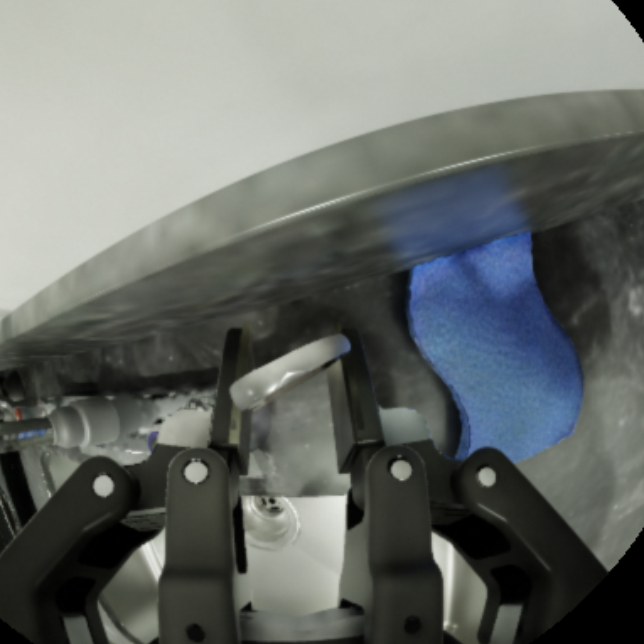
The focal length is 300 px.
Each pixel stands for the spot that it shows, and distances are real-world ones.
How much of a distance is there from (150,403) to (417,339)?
0.524ft

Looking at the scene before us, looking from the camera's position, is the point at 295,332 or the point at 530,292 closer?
the point at 530,292

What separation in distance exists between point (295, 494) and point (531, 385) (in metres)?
0.143

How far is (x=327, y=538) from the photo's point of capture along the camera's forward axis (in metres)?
0.306

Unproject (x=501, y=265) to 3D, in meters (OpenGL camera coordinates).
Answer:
(0.084, 0.023, -0.122)

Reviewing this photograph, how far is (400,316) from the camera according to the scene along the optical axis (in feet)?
0.504

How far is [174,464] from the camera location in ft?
0.159

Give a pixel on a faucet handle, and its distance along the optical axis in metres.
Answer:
(279, 381), 0.052 metres

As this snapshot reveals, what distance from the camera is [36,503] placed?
270mm

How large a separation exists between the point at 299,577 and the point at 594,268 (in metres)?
0.457

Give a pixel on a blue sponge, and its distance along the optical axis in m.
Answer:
[499,363], 0.121 m

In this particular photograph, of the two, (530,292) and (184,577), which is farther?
(530,292)

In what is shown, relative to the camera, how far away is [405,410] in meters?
0.070

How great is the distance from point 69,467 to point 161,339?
355 mm

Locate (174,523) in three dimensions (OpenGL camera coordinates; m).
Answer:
(-0.024, -0.036, -0.040)

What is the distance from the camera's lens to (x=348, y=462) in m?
0.068

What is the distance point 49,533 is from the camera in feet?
0.097

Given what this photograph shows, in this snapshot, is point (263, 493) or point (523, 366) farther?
point (263, 493)

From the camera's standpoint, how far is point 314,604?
302mm
